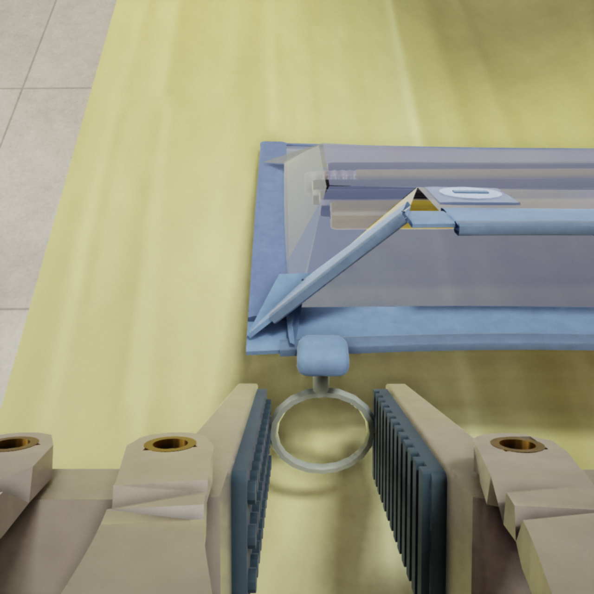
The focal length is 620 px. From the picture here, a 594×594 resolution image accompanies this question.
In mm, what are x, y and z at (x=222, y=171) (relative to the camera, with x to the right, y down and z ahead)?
(-26, -44, 217)

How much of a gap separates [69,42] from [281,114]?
58.77 inches

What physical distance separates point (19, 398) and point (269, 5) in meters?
0.200

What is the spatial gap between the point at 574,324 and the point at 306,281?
0.056m

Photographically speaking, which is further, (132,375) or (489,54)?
(489,54)

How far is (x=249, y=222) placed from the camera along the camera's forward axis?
204mm

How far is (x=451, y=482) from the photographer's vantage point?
7.7cm

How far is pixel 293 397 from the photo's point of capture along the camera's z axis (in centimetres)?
12.7

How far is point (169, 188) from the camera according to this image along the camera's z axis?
21.3 centimetres

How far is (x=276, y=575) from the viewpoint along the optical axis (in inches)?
5.64

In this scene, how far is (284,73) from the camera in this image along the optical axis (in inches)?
9.79

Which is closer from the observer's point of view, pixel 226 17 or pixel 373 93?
pixel 373 93

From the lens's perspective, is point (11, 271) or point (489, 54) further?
point (11, 271)

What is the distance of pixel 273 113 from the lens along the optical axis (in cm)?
23.5

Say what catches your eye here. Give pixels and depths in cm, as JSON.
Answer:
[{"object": "blue pen pouch", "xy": [517, 288], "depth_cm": 14.2}]

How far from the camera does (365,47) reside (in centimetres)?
25.8

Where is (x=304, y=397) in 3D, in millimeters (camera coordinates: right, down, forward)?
(2, 20, 126)

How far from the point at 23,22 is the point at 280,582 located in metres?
1.744
